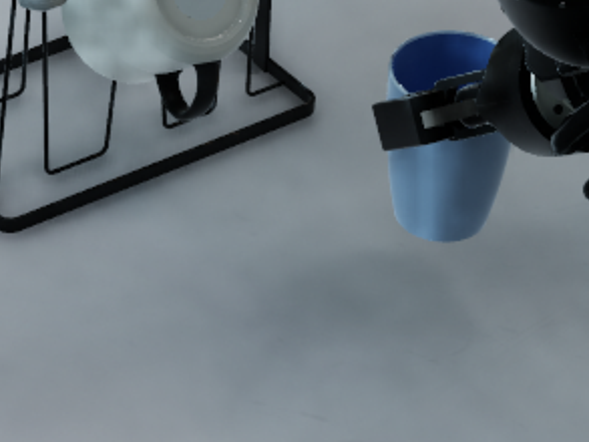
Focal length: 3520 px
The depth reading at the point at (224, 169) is 2.16 meters.
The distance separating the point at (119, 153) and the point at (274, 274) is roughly 0.14 meters.
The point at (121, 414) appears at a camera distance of 1.99 meters.
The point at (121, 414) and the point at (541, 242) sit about 0.30 meters from each other.
